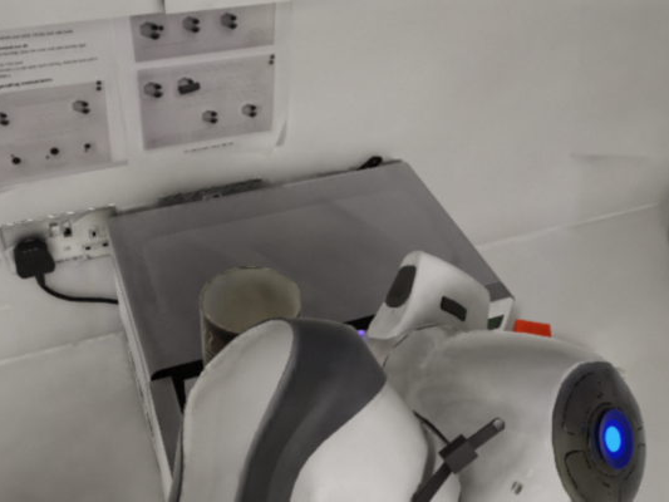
1. For this image, determine the depth of the black plug near (29, 265). (in cm)
~95.2 cm
2. Next, the distance between the point at (158, 60) and the black plug near (29, 265). (in cm)
~31.9 cm
3. Could you estimate how far the point at (419, 79) is from the camera, in cm?
~103.4 cm
